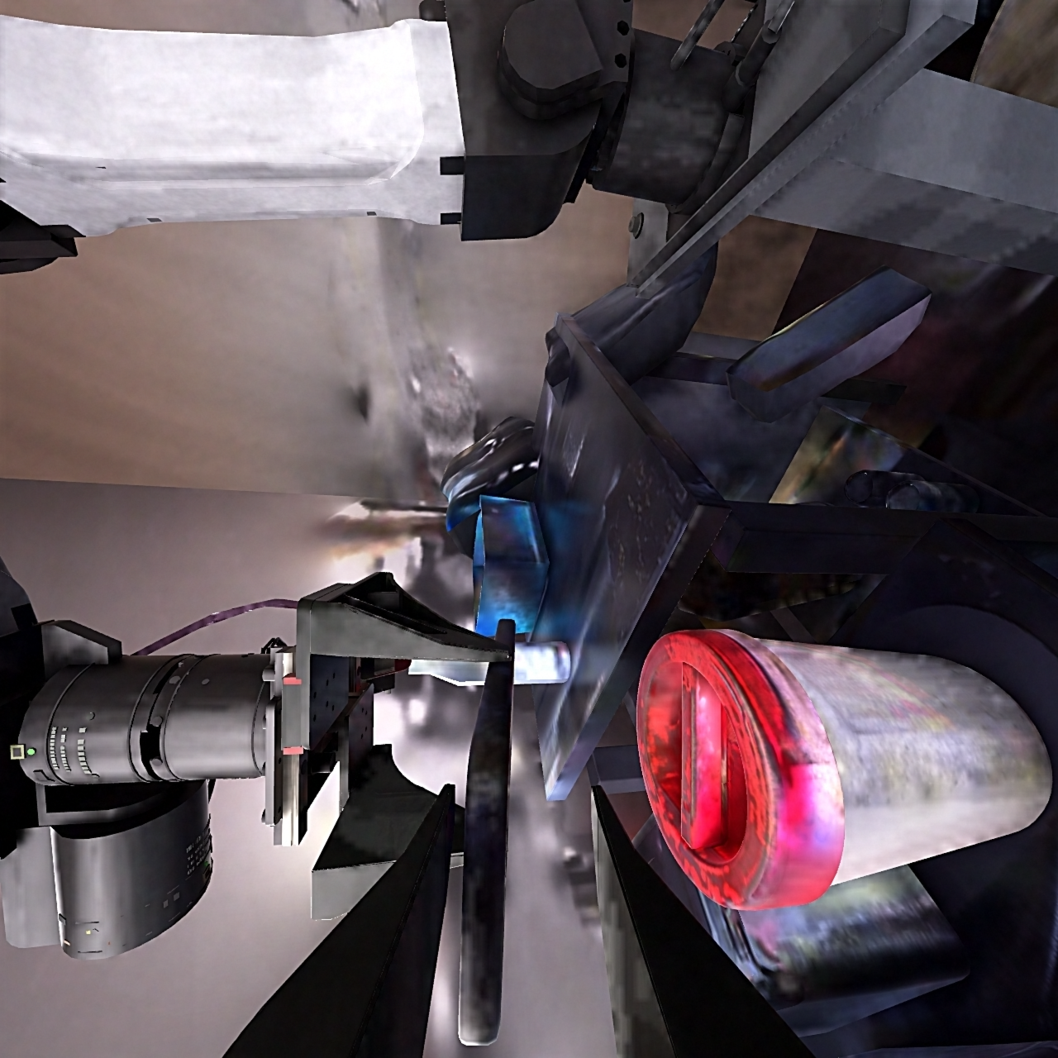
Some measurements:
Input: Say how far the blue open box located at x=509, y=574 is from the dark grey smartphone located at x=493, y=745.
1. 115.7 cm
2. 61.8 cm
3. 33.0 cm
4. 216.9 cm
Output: 2
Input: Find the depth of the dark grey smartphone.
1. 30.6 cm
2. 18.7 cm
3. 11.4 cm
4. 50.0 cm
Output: 3
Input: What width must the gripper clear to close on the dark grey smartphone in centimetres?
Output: 1.1 cm
